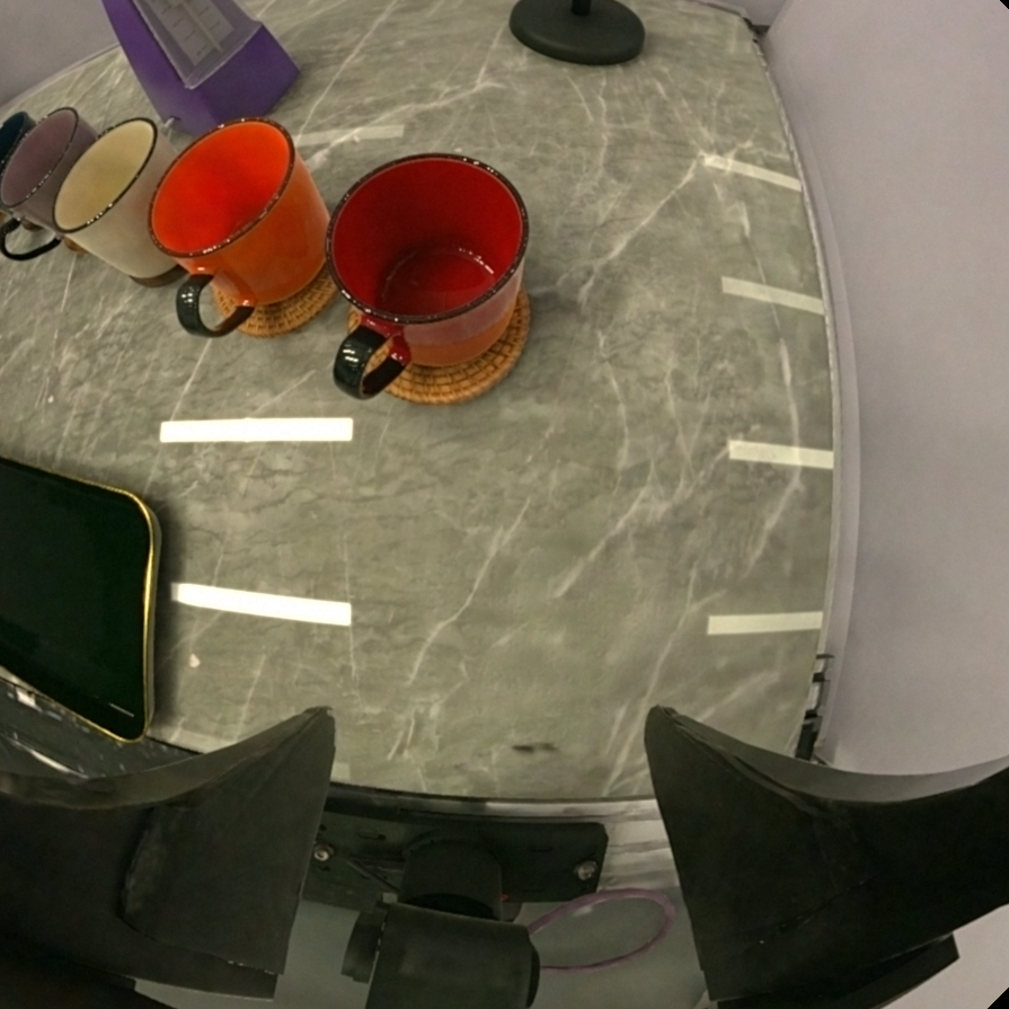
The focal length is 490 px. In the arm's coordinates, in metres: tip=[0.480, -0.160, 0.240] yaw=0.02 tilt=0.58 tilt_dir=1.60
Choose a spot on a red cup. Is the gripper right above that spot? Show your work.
Red cup: at (436, 267)
Going straight down, the gripper lands at: (490, 590)
Gap right in the image ≈ -0.030 m
Gap up in the image ≈ 0.188 m
Image right, in the arm's axes = (cos(yaw), sin(yaw)) = (cos(0.02), sin(0.02)) = (1.000, 0.020)
Image up, in the arm's axes = (-sin(yaw), cos(yaw)) = (-0.020, 1.000)
Move = gap right × image right + gap up × image up = -0.030 × (1.000, 0.020) + 0.188 × (-0.020, 1.000) = (-0.034, 0.187) m
Target = tip + move = (0.480, -0.160) + (-0.034, 0.187) = (0.446, 0.027) m
Distance to move = √((-0.034)² + 0.187²) = 0.190 m
Lined up (within 0.02 m)? 0.190 ≥ 0.02, so no
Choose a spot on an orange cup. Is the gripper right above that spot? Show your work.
Orange cup: at (241, 217)
Going straight down, the gripper lands at: (490, 590)
Gap right in the image ≈ -0.165 m
Gap up in the image ≈ 0.241 m
Image right, in the arm's axes = (cos(yaw), sin(yaw)) = (cos(0.02), sin(0.02)) = (1.000, 0.020)
Image up, in the arm's axes = (-sin(yaw), cos(yaw)) = (-0.020, 1.000)
Move = gap right × image right + gap up × image up = -0.165 × (1.000, 0.020) + 0.241 × (-0.020, 1.000) = (-0.170, 0.238) m
Target = tip + move = (0.480, -0.160) + (-0.170, 0.238) = (0.310, 0.078) m
Distance to move = √((-0.170)² + 0.238²) = 0.292 m
Lined up (within 0.02 m)? 0.292 ≥ 0.02, so no
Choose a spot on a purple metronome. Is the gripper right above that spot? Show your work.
Purple metronome: at (237, 98)
Going straight down, the gripper lands at: (490, 590)
Gap right in the image ≈ -0.189 m
Gap up in the image ≈ 0.355 m
Image right, in the arm's axes = (cos(yaw), sin(yaw)) = (cos(0.02), sin(0.02)) = (1.000, 0.020)
Image up, in the arm's axes = (-sin(yaw), cos(yaw)) = (-0.020, 1.000)
Move = gap right × image right + gap up × image up = -0.189 × (1.000, 0.020) + 0.355 × (-0.020, 1.000) = (-0.196, 0.351) m
Target = tip + move = (0.480, -0.160) + (-0.196, 0.351) = (0.284, 0.191) m
Distance to move = √((-0.196)² + 0.351²) = 0.402 m
Lined up (within 0.02 m)? 0.402 ≥ 0.02, so no
